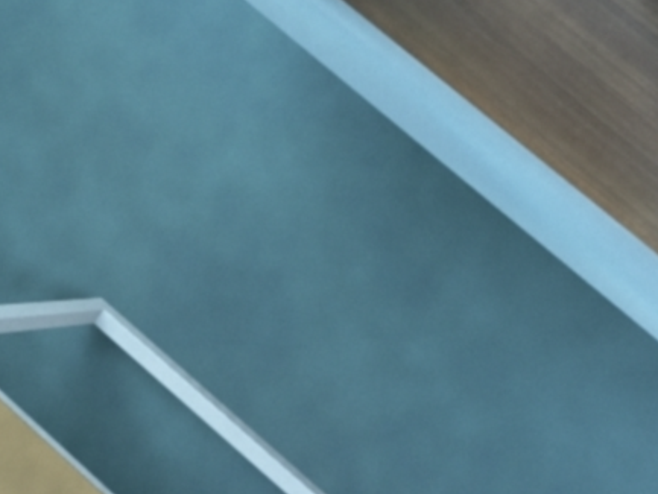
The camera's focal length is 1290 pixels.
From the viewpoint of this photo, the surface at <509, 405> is two hundred fifty-six centimetres away.
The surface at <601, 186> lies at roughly one hundred seventy-seven centimetres from the camera.
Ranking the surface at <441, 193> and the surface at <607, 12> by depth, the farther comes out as the surface at <441, 193>.
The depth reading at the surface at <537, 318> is two hundred fifty-five centimetres.
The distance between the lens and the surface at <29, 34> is two hundred ninety-four centimetres.
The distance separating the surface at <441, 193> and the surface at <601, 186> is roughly eighty-five centimetres.
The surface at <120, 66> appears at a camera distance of two hundred eighty-six centimetres.
